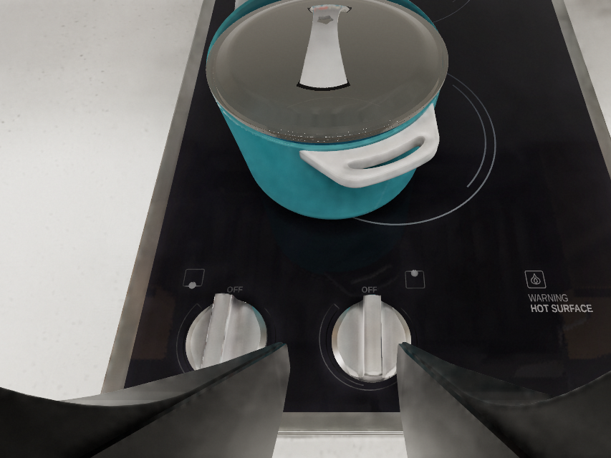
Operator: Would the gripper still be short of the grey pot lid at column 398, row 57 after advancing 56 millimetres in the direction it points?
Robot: Yes
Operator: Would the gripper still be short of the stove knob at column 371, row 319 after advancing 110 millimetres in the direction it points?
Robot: No
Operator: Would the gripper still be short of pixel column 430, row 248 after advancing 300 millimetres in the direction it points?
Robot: No
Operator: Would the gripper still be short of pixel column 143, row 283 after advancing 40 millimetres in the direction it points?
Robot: Yes
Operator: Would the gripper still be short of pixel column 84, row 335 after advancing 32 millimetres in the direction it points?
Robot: Yes
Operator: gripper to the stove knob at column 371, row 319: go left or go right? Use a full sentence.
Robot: For alignment with the stove knob at column 371, row 319, the direction of travel is right.
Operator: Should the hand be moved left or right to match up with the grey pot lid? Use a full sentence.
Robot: With respect to the fingers, the grey pot lid is located on the right.
